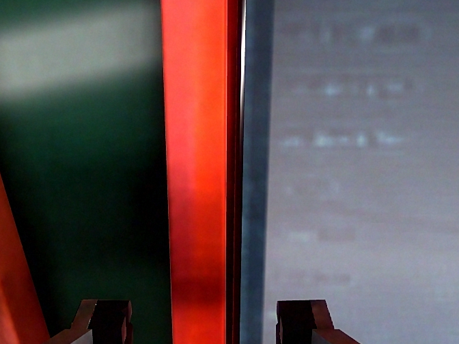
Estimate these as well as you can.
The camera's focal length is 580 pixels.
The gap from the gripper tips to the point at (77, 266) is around 6.8 cm.
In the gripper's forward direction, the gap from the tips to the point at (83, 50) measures 4.4 cm.
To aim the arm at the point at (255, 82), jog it 1.6 cm to the right and 6.9 cm up.
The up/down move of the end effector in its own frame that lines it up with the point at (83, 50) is 7.6 cm up.
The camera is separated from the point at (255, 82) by 18.5 cm.
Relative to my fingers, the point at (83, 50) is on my left.
